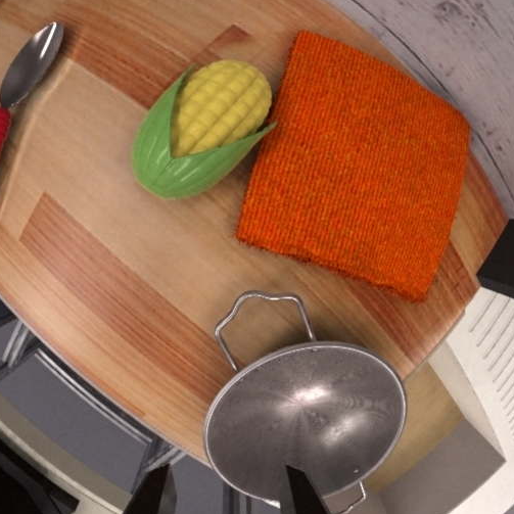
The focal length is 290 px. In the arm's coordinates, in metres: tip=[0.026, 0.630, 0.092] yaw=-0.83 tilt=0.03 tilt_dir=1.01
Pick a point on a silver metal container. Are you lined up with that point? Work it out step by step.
Silver metal container: at (282, 419)
Going straight down, the gripper lands at: (228, 434)
Error right in the picture ≈ 0.030 m
Error up in the picture ≈ -0.003 m
Picture right, in the arm's axes = (cos(yaw), sin(yaw)) = (cos(-0.83), sin(-0.83)) = (0.675, -0.738)
Picture up, in the arm's axes = (-sin(yaw), cos(yaw)) = (0.738, 0.675)
Move = error right × picture right + error up × picture up = 0.030 × (0.675, -0.738) + (-0.003) × (0.738, 0.675) = (0.018, -0.024) m
Goal = tip + move = (0.026, 0.630) + (0.018, -0.024) = (0.044, 0.606) m
Length of the move = √(0.018² + (-0.024)²) = 0.030 m
Lined up (within 0.02 m)? 0.030 ≥ 0.02, so no
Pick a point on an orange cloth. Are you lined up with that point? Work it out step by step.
Orange cloth: at (395, 157)
Going straight down, the gripper lands at: (228, 434)
Error right in the picture ≈ 0.076 m
Error up in the picture ≈ 0.136 m
Picture right, in the arm's axes = (cos(yaw), sin(yaw)) = (cos(-0.83), sin(-0.83)) = (0.675, -0.738)
Picture up, in the arm's axes = (-sin(yaw), cos(yaw)) = (0.738, 0.675)
Move = error right × picture right + error up × picture up = 0.076 × (0.675, -0.738) + 0.136 × (0.738, 0.675) = (0.152, 0.036) m
Goal = tip + move = (0.026, 0.630) + (0.152, 0.036) = (0.178, 0.666) m
Length of the move = √(0.152² + 0.036²) = 0.156 m
Lined up (within 0.02 m)? 0.156 ≥ 0.02, so no
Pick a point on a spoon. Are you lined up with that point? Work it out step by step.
Spoon: at (32, 69)
Going straight down, the gripper lands at: (228, 434)
Error right in the picture ≈ -0.112 m
Error up in the picture ≈ 0.201 m
Picture right, in the arm's axes = (cos(yaw), sin(yaw)) = (cos(-0.83), sin(-0.83)) = (0.675, -0.738)
Picture up, in the arm's axes = (-sin(yaw), cos(yaw)) = (0.738, 0.675)
Move = error right × picture right + error up × picture up = -0.112 × (0.675, -0.738) + 0.201 × (0.738, 0.675) = (0.073, 0.218) m
Goal = tip + move = (0.026, 0.630) + (0.073, 0.218) = (0.099, 0.848) m
Length of the move = √(0.073² + 0.218²) = 0.230 m
Lined up (within 0.02 m)? 0.230 ≥ 0.02, so no
